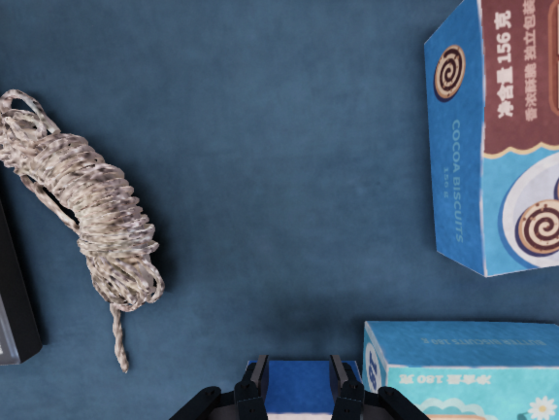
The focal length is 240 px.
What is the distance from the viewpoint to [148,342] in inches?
8.67

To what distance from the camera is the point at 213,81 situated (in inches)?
7.38

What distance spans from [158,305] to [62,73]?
0.646 ft

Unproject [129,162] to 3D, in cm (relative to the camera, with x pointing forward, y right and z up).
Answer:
(20.2, -11.6, 3.8)

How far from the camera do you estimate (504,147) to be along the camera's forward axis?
0.124 meters

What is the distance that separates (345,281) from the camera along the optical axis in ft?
0.646

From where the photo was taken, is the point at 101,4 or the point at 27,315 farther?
the point at 27,315

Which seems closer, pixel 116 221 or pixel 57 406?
pixel 116 221

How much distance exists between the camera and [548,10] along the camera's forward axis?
0.113 meters

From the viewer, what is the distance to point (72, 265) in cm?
21.7

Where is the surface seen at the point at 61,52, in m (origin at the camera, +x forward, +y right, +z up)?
(0.196, -0.162, 0.118)

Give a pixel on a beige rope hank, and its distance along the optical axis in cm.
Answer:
(111, 269), 17.7 cm

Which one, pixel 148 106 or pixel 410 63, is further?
pixel 148 106

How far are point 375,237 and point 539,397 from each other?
0.144 metres

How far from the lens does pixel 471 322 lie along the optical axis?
189 millimetres

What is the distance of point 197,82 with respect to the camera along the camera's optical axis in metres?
0.189

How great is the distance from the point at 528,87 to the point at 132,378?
0.359 m
